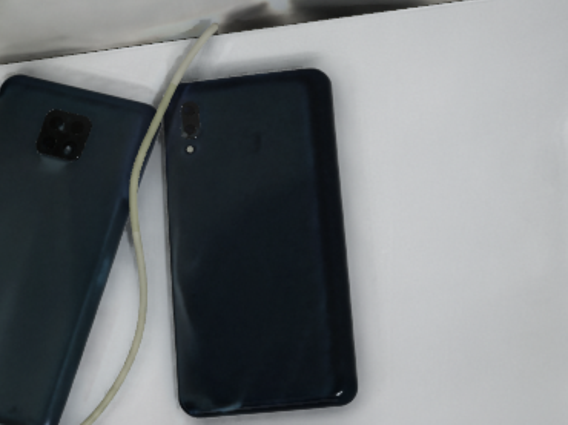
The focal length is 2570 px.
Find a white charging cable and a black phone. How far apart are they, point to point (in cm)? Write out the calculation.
White charging cable: at (135, 235), depth ≈ 116.9 cm
Black phone: at (254, 269), depth ≈ 115.8 cm
Gap across the image ≈ 5.5 cm
Depth gap = 116.9 - 115.8 = 1.1 cm
Straight-line distance = √(gap across the image² + depth gap²) = √(5.5² + 1.1²) = 5.6 cm
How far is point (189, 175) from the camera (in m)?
1.175
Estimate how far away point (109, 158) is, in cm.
118.0
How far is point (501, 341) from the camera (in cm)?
114.6
